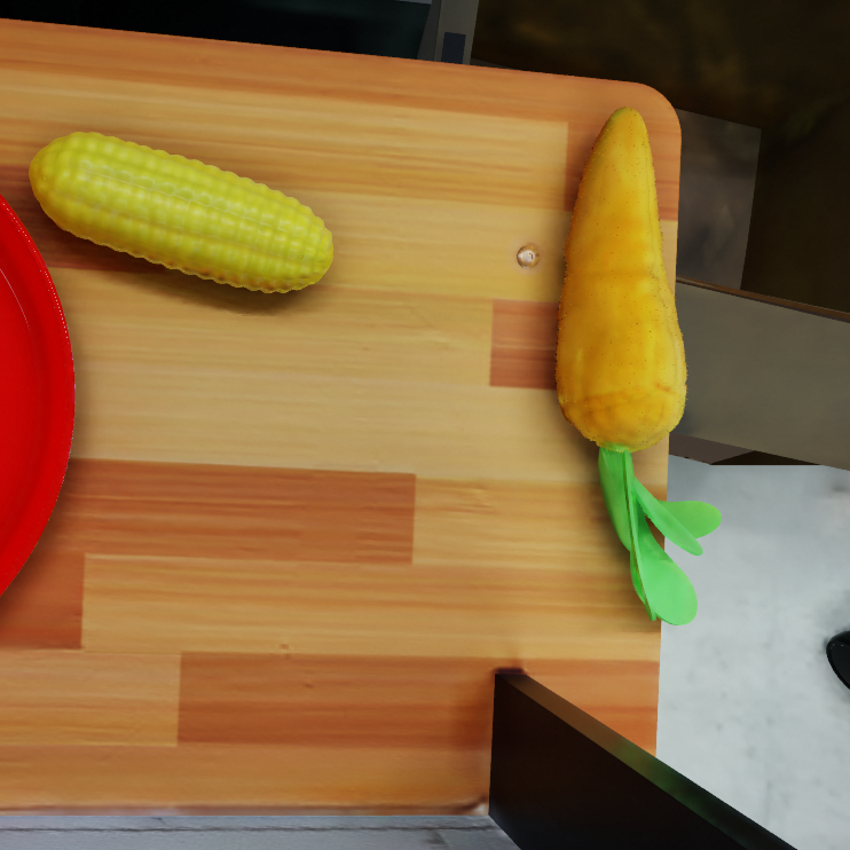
- What's the end-to-end length of the yellow corn? Tell me briefly.
- Roughly 9.2 cm at its longest.
- Not the length, the width: how wide is the yellow corn? Tell me briefly.
- Roughly 3.2 cm.
